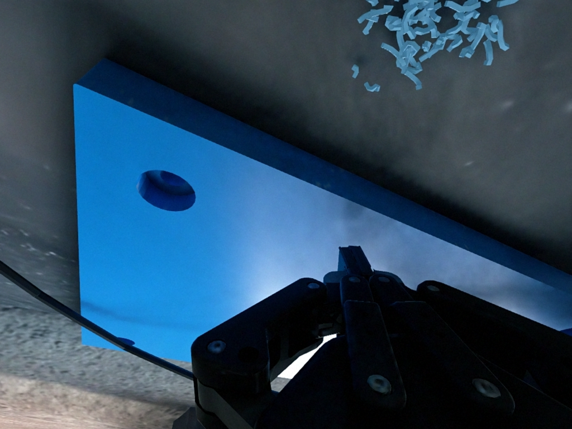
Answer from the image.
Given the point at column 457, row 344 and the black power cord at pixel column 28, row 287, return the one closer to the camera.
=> For the point at column 457, row 344 versus the black power cord at pixel column 28, row 287, closer to the camera is the point at column 457, row 344.
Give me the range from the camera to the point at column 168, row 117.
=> The point at column 168, row 117 appears at a camera distance of 0.123 metres.
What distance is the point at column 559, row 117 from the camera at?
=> By my estimate, the point at column 559, row 117 is 0.139 metres from the camera.
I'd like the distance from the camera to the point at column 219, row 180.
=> The range from the camera to the point at column 219, row 180 is 0.144 metres.
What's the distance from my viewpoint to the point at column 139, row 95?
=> From the viewpoint of this photo, the point at column 139, row 95 is 0.122 metres away.
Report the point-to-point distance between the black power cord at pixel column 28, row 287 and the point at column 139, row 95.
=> In the real scene, the black power cord at pixel column 28, row 287 and the point at column 139, row 95 are separated by 0.209 metres, point to point.
